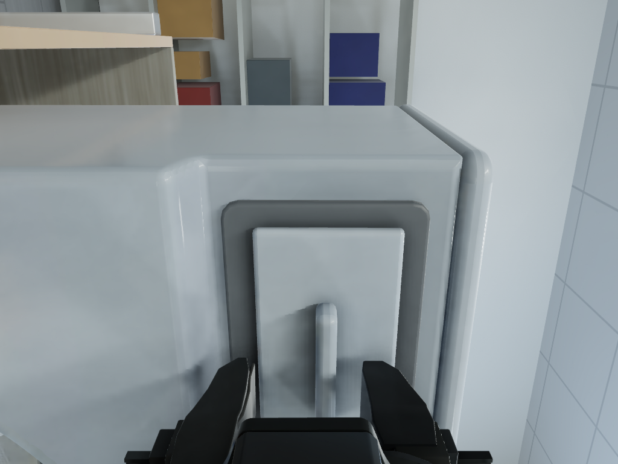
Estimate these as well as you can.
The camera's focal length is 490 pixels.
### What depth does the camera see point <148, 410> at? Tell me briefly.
Looks like 6.7 in.

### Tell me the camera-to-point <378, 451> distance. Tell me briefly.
3.8 in from the camera.

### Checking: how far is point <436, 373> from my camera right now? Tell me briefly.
Roughly 7.4 in from the viewpoint.

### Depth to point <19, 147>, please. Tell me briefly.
6.7 in, roughly.

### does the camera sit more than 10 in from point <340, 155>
nope

